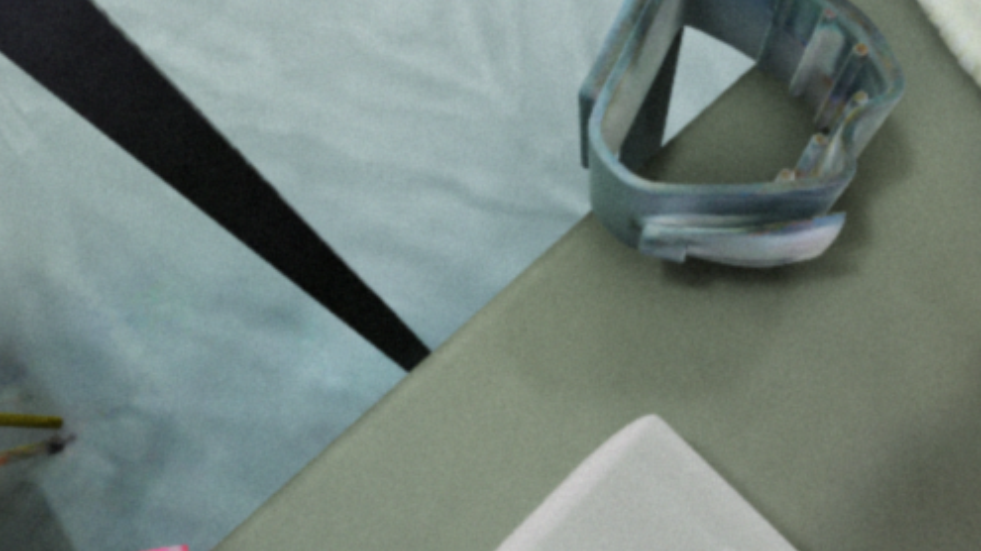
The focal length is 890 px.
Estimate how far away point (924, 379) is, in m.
0.146
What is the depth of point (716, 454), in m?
0.146
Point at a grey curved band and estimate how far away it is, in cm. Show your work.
Position in the image: (781, 217)
Opposite edges: (600, 48), (853, 174)
Size in the image = √((853 − 600)² + (174 − 48)²) = 283 px
Actual size ≈ 4.2 cm
Distance = focal length × actual size / size in the image = 890 × 4.2 / 283 = 13.2 cm
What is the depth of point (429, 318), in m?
1.495
